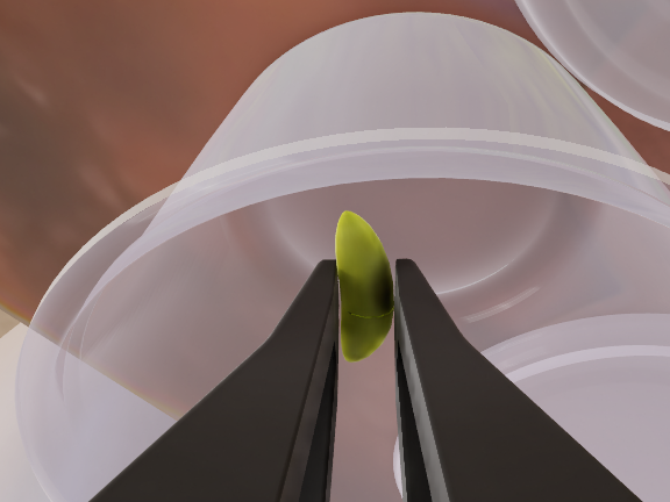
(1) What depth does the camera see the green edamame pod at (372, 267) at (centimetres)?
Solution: 13.1 centimetres.
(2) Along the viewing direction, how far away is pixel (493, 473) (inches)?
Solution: 3.0 inches.
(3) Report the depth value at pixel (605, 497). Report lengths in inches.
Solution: 2.9 inches.
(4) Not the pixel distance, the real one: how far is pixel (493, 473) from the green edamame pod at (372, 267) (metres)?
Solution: 0.058 metres.
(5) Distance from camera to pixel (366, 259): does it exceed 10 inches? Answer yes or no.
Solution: No.
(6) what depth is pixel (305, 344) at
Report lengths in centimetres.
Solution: 10.5 centimetres.
